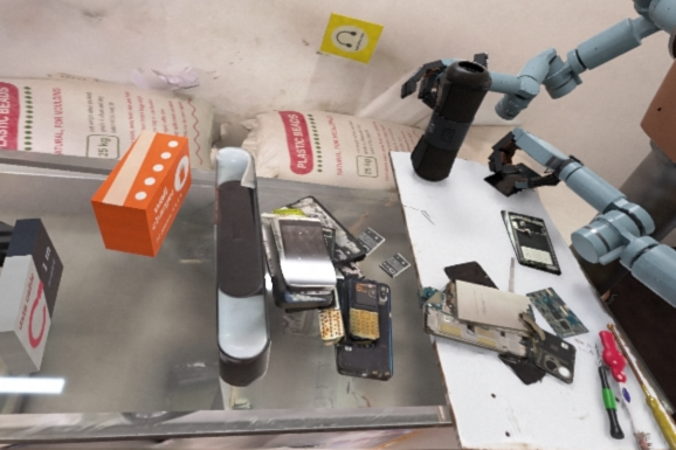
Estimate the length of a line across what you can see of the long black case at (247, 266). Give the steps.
True span ≈ 7.4 cm
Edges: (215, 267), (265, 266)
Span in the image = √((265 - 215)² + (267 - 266)²) = 50 px
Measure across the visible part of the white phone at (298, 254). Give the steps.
True span ≈ 8.6 cm
Edges: (278, 259), (327, 247)
Span in the image = √((327 - 278)² + (259 - 247)²) = 50 px
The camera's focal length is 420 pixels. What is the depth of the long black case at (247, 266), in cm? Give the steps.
Depth = focal length × true span / span in the image = 420 × 7.4 / 50 = 62.2 cm
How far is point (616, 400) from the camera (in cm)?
61.0
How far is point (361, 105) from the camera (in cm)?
186.3
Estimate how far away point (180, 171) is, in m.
0.768
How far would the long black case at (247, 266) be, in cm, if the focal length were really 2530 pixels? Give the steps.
Depth = focal length × true span / span in the image = 2530 × 7.4 / 50 = 374.4 cm
